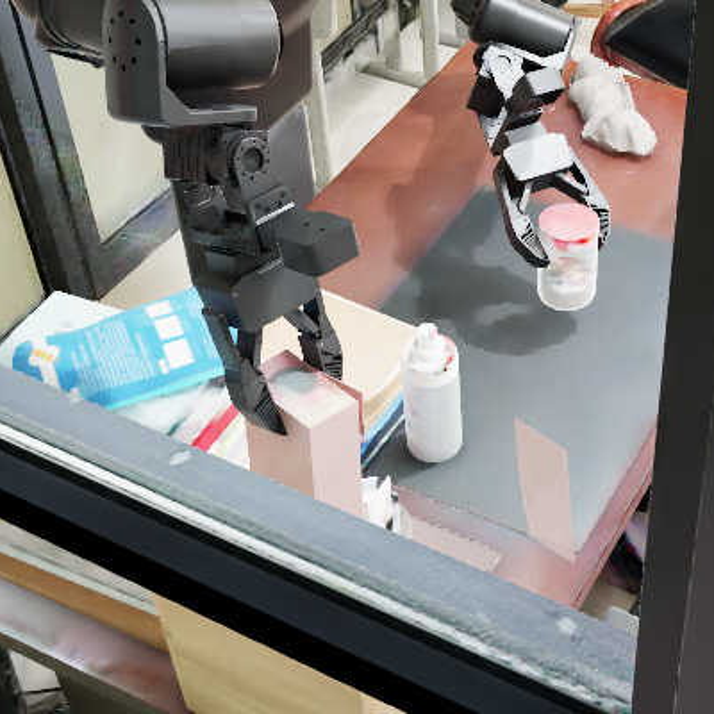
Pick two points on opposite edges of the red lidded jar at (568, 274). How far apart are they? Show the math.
Physical size ~ 6.9 cm
Edge pixels: (537, 274), (596, 274)
Apparent size = 596 - 537 = 59 px
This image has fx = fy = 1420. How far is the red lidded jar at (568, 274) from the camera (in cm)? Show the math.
Depth = focal length * physical size / apparent size = 1420 * 6.9 / 59 = 166.1 cm
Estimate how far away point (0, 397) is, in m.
1.099
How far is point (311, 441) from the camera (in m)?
1.177
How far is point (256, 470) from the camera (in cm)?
127.7
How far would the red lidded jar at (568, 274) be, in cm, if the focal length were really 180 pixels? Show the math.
Depth = focal length * physical size / apparent size = 180 * 6.9 / 59 = 21.1 cm
